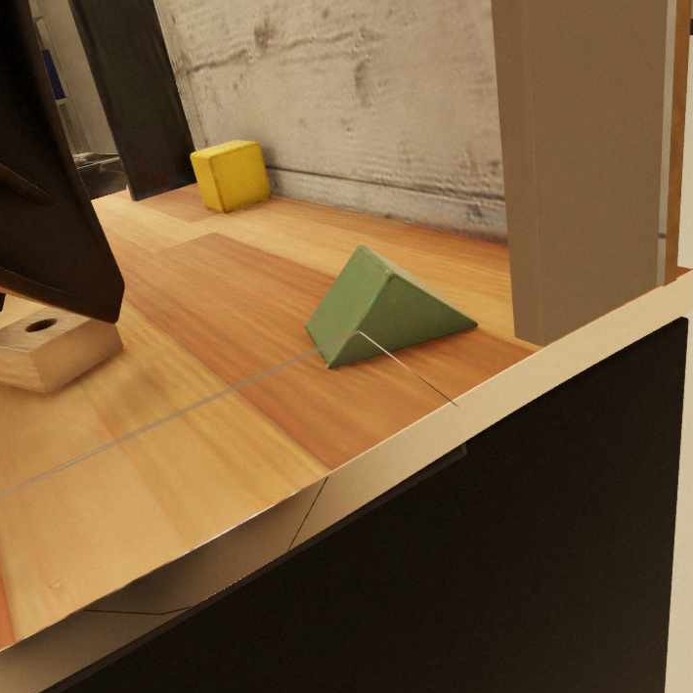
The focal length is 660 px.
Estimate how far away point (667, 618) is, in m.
0.227
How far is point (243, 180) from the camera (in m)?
0.334
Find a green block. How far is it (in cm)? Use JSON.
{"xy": [370, 306], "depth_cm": 16.0}
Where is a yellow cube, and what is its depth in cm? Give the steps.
Pixel: (234, 181)
Edge pixels: (222, 143), (242, 208)
Apparent span = sqrt((242 - 222)^2 + (208 - 143)^2) = 68 px
Physical span: about 3.7 cm
Distance = focal length * physical span / apparent span = 660 * 3.7 / 68 = 35.9 cm
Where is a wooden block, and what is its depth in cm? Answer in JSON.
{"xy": [10, 351], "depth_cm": 18.7}
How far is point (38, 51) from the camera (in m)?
0.143
